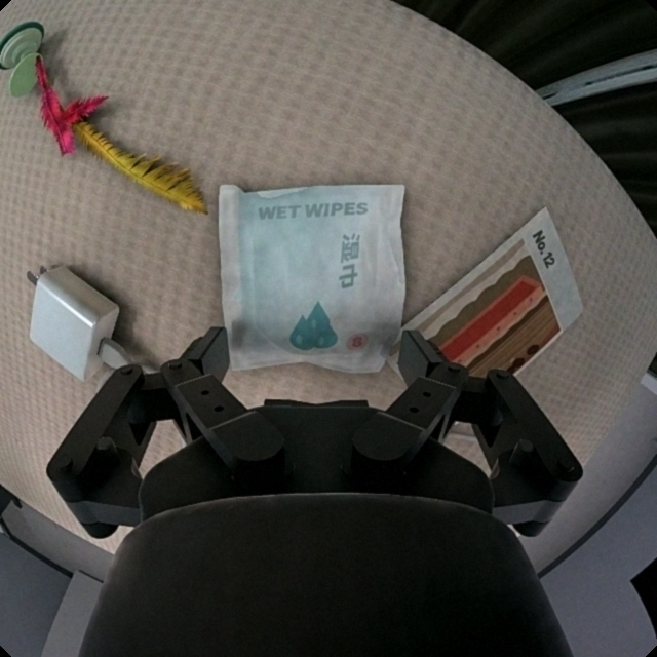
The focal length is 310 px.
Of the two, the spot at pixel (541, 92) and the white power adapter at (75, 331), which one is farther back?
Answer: The spot at pixel (541, 92)
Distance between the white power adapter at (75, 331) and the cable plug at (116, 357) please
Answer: Approximately 1.2 inches
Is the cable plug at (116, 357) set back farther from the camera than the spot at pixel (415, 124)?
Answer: Yes
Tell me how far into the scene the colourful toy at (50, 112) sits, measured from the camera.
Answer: Approximately 3.8 inches
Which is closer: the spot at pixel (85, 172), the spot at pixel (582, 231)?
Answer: The spot at pixel (85, 172)
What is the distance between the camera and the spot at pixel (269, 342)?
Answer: Approximately 6.3 inches
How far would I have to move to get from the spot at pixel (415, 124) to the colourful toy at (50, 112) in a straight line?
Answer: Approximately 8.1 inches
